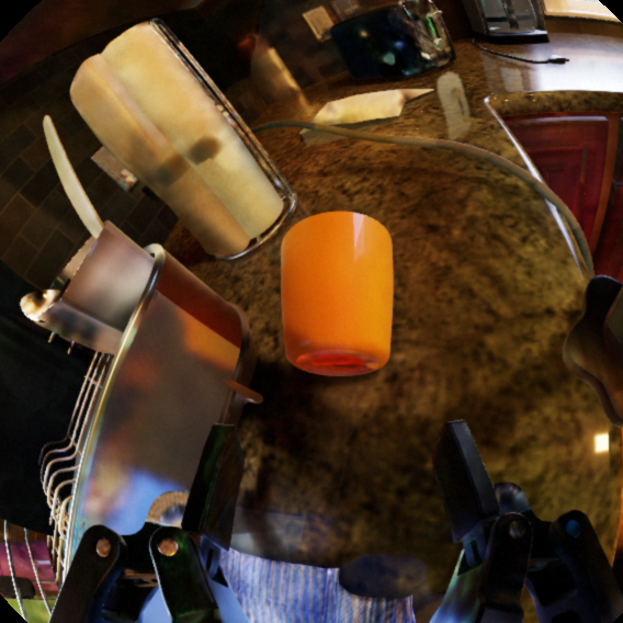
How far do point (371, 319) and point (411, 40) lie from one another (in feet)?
1.950

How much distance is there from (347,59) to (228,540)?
84.3cm

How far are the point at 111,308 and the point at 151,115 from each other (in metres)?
0.220

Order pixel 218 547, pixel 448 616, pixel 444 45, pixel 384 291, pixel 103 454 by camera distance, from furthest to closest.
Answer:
pixel 444 45 > pixel 384 291 > pixel 103 454 > pixel 218 547 > pixel 448 616

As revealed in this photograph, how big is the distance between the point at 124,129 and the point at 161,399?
0.257 meters

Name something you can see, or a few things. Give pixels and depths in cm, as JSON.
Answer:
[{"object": "toaster", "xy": [416, 46], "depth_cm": 37.4}, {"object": "paper towel stand", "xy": [200, 81], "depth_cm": 21.2}, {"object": "grey dish rack", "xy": [176, 377], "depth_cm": 12.7}, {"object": "power cord", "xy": [417, 142], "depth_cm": 23.4}, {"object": "orange plastic cup", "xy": [317, 293], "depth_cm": 14.5}, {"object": "pale flat sheet", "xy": [384, 104], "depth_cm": 38.3}]

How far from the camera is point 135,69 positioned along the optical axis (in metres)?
0.167

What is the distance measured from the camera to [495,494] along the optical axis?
0.058 metres

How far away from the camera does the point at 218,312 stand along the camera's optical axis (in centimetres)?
16.0

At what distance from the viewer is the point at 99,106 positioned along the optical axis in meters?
0.178

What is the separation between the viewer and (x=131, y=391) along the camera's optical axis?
0.347ft

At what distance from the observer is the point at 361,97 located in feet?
1.438

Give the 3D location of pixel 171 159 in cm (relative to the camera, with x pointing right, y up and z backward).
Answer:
(-14.1, 15.3, -24.3)

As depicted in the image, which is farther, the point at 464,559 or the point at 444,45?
the point at 444,45

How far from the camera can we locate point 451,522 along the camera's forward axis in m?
0.067

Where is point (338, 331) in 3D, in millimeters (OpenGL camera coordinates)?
(13, -10, -136)

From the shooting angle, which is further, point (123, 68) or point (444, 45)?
point (444, 45)

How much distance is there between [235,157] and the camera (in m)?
0.270
